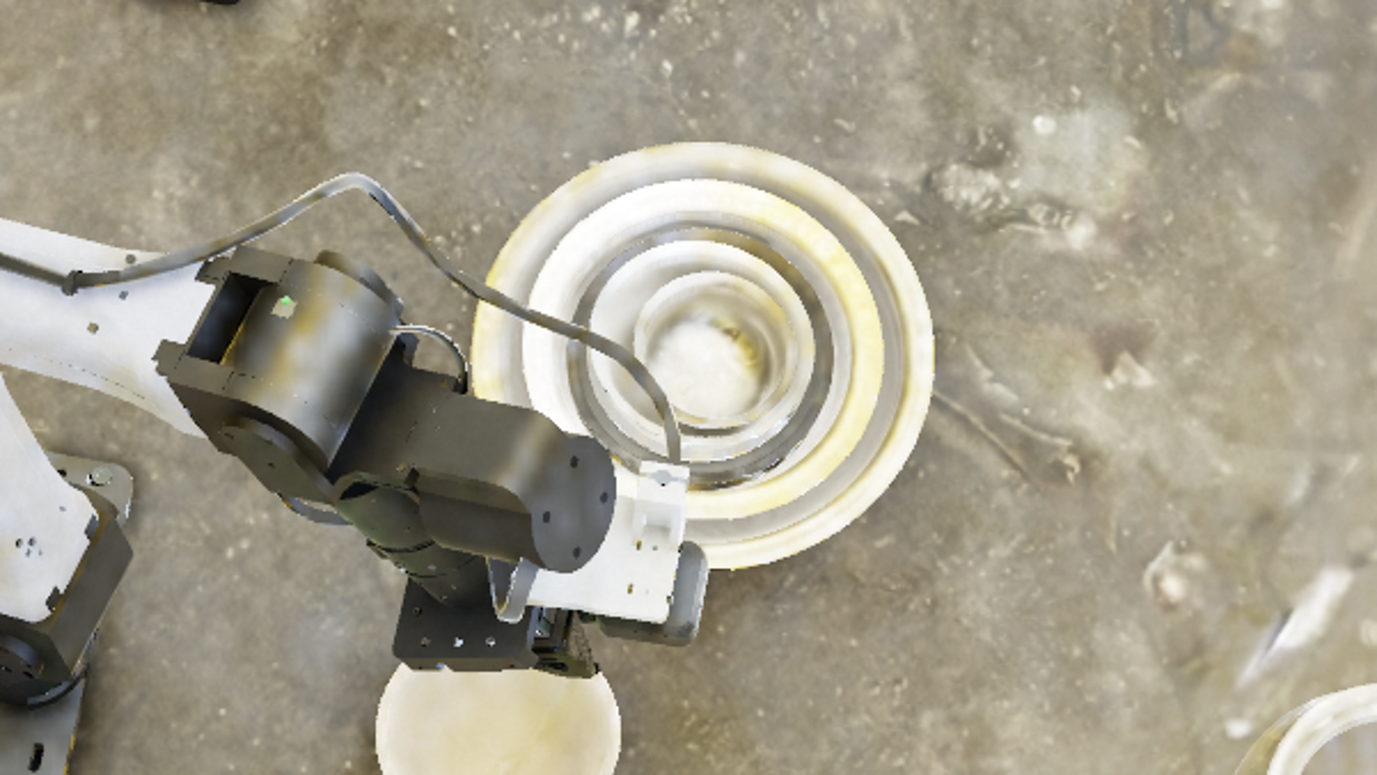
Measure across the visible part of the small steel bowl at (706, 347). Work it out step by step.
Real span ≈ 8.2 cm
Opposite edges: (673, 281), (764, 414)
Span in the image = √((764 - 673)² + (414 - 281)²) = 161 px
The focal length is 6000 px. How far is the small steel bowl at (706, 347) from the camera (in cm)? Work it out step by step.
Depth = focal length × real span / span in the image = 6000 × 8.2 / 161 = 305.6 cm
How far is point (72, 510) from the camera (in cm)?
274.3
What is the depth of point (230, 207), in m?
3.00
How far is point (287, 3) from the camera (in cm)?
305.0
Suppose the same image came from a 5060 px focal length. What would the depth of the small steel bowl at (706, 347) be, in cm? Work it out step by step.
Depth = focal length × real span / span in the image = 5060 × 8.2 / 161 = 257.7 cm
